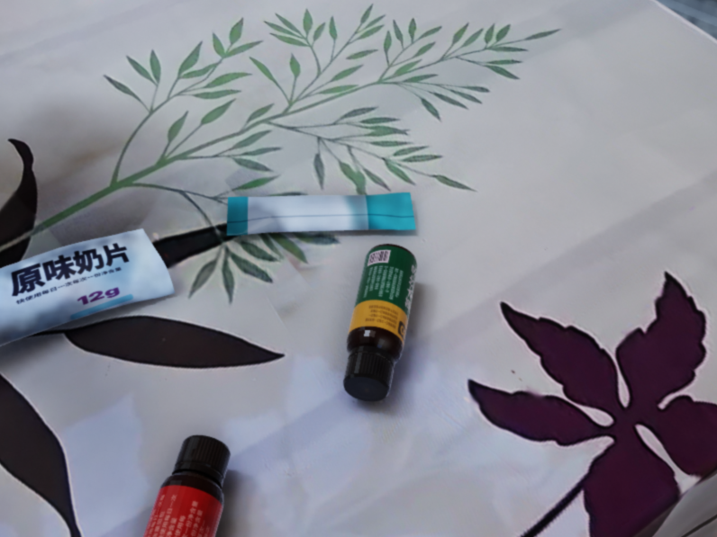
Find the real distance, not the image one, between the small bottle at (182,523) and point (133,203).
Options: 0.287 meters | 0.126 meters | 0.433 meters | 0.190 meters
0.190 meters
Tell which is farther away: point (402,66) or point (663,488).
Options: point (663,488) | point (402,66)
point (402,66)
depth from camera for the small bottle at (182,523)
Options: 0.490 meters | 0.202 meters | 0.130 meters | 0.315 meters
0.315 meters
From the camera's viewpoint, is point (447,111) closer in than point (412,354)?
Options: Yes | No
No
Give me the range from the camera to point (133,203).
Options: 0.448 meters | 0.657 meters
0.448 meters
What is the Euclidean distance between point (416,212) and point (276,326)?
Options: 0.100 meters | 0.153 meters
0.100 meters
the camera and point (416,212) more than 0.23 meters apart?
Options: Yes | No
Yes
